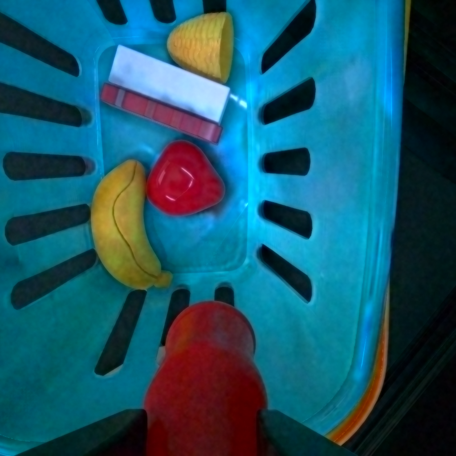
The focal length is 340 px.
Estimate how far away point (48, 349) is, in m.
0.175
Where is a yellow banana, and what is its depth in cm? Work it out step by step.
Pixel: (120, 205)
Opposite edges: (110, 171), (141, 289)
Size in the image = √((141 − 110)² + (289 − 171)²) = 122 px
Actual size ≈ 8.0 cm
Distance from the camera = focal length × actual size ÷ size in the image = 340 × 8.0 ÷ 122 = 22.3 cm
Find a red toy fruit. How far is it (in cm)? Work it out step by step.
Pixel: (192, 190)
Opposite edges: (150, 203), (209, 162)
Size in the image = √((209 − 150)² + (203 − 162)²) = 72 px
Actual size ≈ 4.9 cm
Distance from the camera = focal length × actual size ÷ size in the image = 340 × 4.9 ÷ 72 = 23.1 cm
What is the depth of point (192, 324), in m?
0.099
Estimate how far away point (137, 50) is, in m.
0.224
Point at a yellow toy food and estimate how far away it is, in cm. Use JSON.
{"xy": [204, 52], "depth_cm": 19.4}
